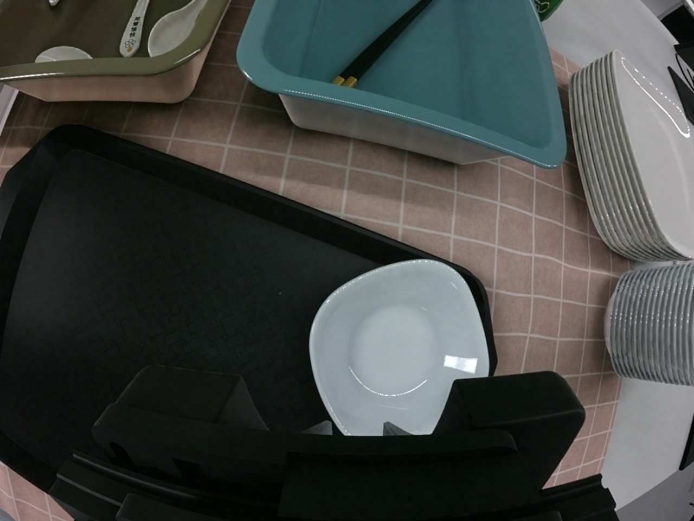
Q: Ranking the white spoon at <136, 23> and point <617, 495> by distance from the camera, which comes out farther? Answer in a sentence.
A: Point <617, 495> is further away.
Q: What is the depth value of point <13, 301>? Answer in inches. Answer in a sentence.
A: Its depth is about 7.0 in.
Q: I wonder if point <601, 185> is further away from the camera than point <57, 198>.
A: Yes
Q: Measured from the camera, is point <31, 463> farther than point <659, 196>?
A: No
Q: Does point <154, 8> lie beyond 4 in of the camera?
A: Yes
